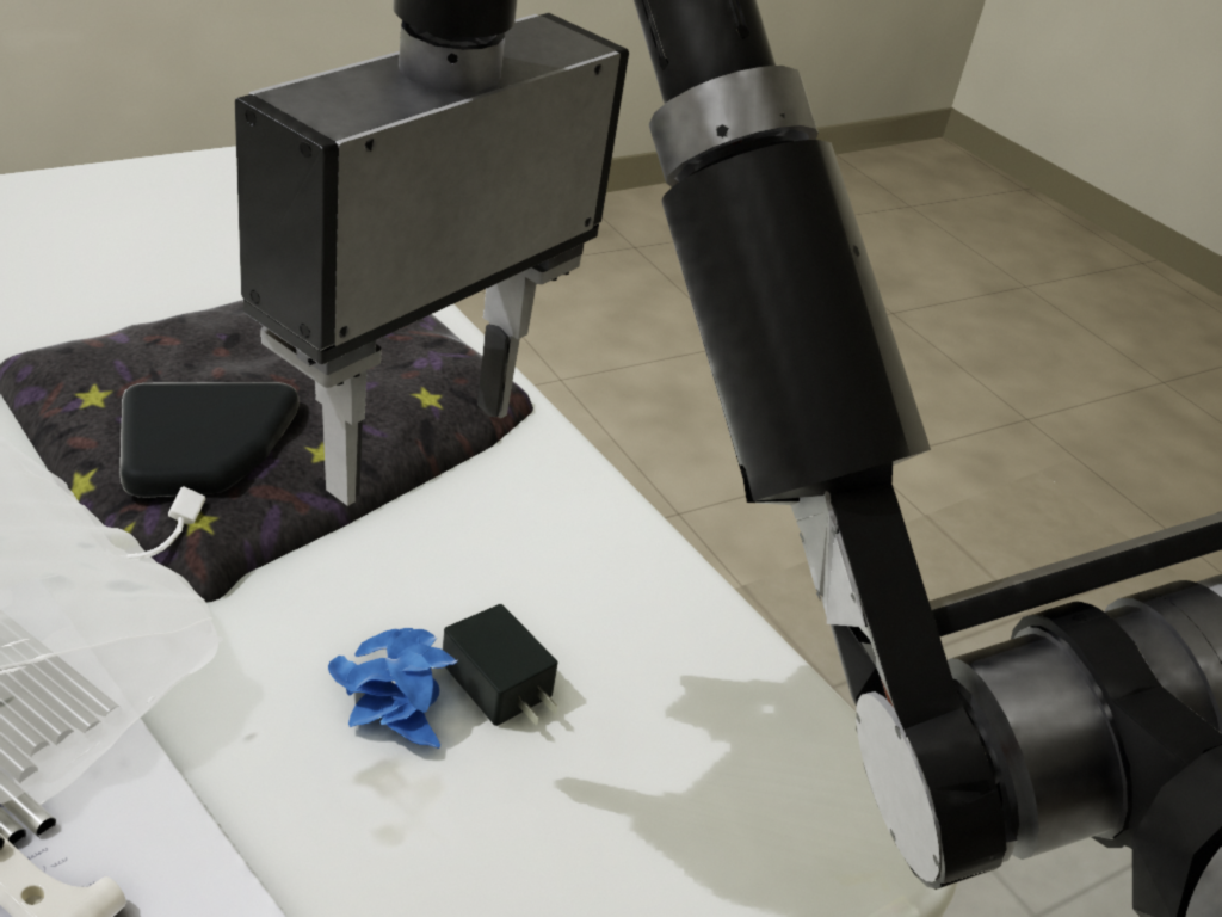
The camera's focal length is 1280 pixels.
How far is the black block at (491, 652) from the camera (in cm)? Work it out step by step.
Real span ≈ 5.8 cm
Endpoints: (463, 619), (535, 704)
Span in the image = √((535 − 463)² + (704 − 619)²) = 111 px
Distance from the camera = focal length × real span / span in the image = 1280 × 5.8 / 111 = 66.9 cm
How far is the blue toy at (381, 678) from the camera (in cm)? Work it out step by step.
Real span ≈ 5.8 cm
Endpoints: (328, 667), (440, 690)
Span in the image = √((440 − 328)² + (690 − 667)²) = 114 px
Distance from the camera = focal length × real span / span in the image = 1280 × 5.8 / 114 = 65.1 cm
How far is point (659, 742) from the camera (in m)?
0.66
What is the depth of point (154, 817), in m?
0.57
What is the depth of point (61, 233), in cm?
97.6
